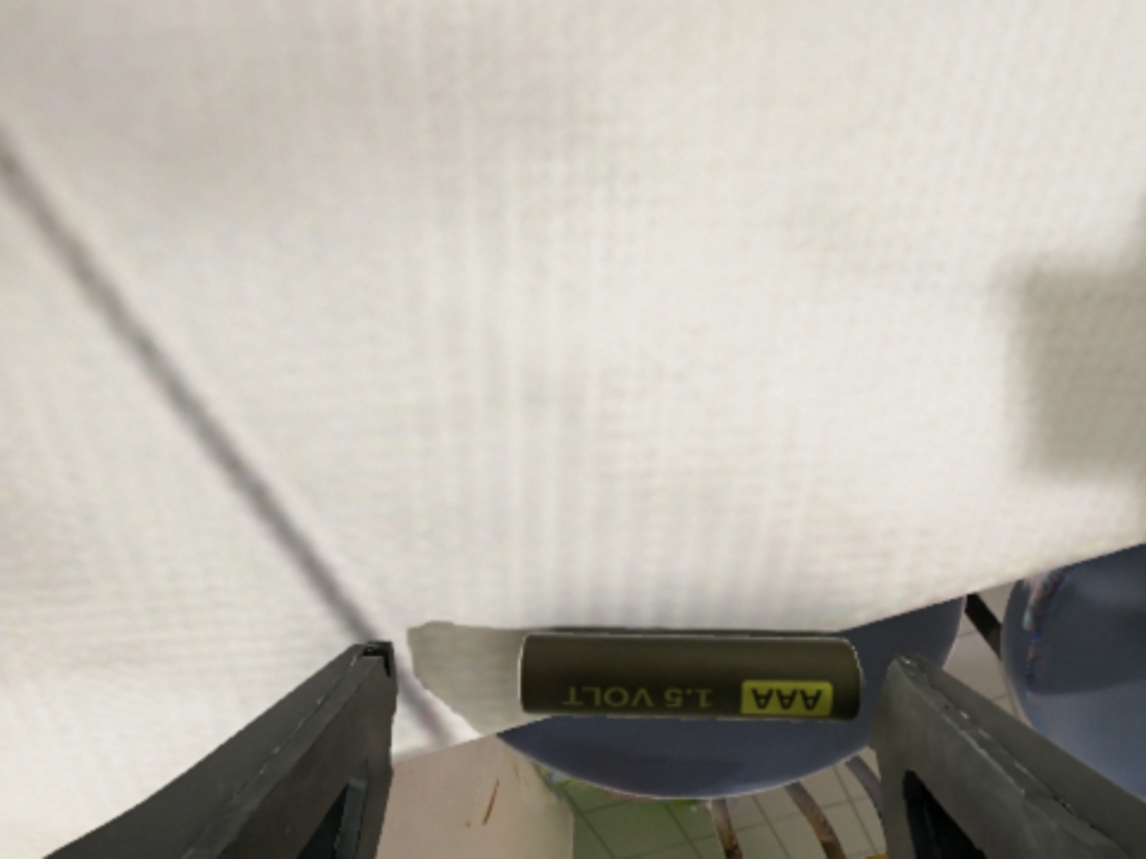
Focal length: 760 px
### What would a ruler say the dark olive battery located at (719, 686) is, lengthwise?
4.3 centimeters

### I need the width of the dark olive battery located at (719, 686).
1.0 centimeters

